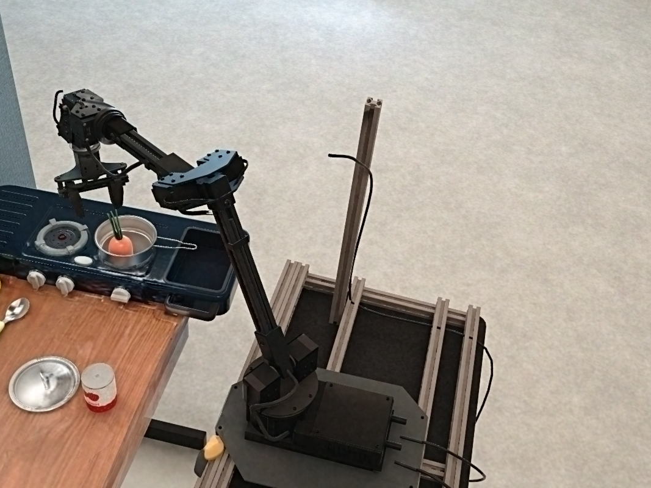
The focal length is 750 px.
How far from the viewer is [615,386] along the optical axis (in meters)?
2.084

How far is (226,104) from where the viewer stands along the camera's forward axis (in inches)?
113.23

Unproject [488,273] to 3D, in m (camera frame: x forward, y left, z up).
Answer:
(2.358, -0.513, -0.093)

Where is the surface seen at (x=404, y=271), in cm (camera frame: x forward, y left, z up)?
(232.4, -24.4, -8.6)

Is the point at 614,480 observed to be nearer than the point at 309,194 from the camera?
Yes

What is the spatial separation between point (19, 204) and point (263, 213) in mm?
1196

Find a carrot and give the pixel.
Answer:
[118, 243]

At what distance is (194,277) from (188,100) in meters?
1.737

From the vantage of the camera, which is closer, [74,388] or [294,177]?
[74,388]

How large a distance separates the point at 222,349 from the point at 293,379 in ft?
3.676

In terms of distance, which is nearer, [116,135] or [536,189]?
[116,135]

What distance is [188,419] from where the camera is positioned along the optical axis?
1870 mm

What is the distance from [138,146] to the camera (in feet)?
3.064

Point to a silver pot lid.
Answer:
(47,394)

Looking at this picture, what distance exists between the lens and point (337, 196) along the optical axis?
2.551 metres

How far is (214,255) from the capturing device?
4.315 ft

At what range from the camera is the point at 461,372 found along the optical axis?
1.159m

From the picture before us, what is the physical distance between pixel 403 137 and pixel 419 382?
1.777 metres

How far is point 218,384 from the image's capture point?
1954 mm
